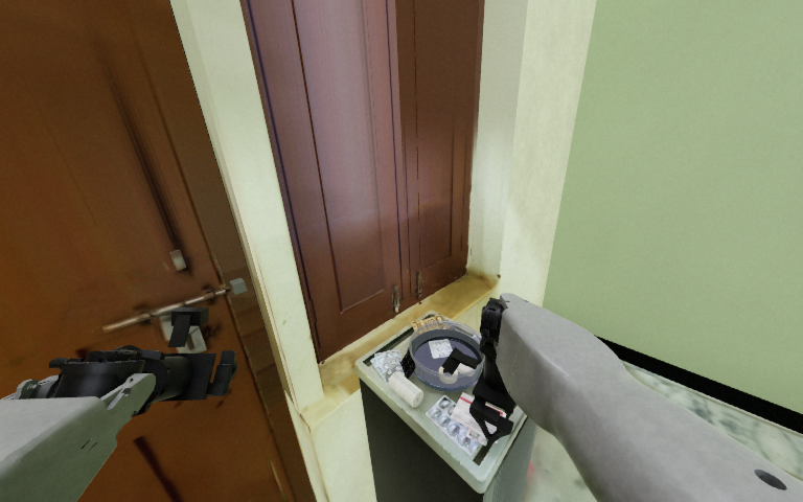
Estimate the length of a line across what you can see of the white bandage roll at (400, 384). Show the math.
Physical size ≈ 8.5 cm
Endpoints: (390, 376), (421, 401)
Size in pixels = √((421 − 390)² + (401 − 376)²) = 40 px
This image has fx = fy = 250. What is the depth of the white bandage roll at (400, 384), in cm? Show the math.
Distance = focal length × physical size ÷ size in pixels = 250 × 8.5 ÷ 40 = 53.1 cm
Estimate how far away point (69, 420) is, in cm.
20.8
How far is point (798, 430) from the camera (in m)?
1.197
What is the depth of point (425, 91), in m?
0.866
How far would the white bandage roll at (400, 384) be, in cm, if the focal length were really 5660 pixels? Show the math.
Distance = focal length × physical size ÷ size in pixels = 5660 × 8.5 ÷ 40 = 1202.8 cm
